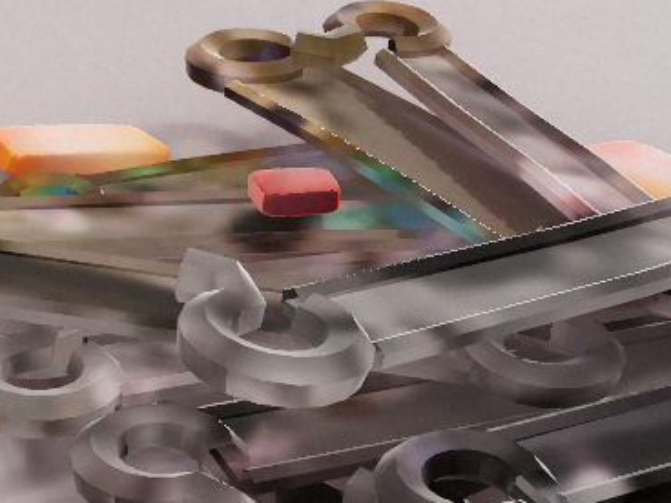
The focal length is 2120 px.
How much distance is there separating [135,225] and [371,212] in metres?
0.034

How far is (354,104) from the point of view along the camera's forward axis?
1.059ft

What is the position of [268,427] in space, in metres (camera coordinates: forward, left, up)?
(0.249, 0.008, -0.021)

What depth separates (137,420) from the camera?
0.804 ft

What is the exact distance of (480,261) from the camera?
0.244 metres

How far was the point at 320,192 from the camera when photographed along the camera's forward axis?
293 millimetres

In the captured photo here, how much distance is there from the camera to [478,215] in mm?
292

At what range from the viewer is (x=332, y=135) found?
1.010ft

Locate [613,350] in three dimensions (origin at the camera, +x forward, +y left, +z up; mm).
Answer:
(256, -34, -12)

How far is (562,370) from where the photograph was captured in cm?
25.1

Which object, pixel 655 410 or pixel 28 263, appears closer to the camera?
pixel 655 410

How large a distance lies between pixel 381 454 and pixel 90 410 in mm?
35

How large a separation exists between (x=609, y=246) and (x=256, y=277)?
4.5 centimetres

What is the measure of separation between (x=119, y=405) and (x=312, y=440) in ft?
0.081

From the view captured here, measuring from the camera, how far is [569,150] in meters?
0.299

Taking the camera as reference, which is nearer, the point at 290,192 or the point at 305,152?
the point at 290,192

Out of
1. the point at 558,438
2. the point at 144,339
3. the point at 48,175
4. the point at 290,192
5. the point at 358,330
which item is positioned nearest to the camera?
the point at 358,330
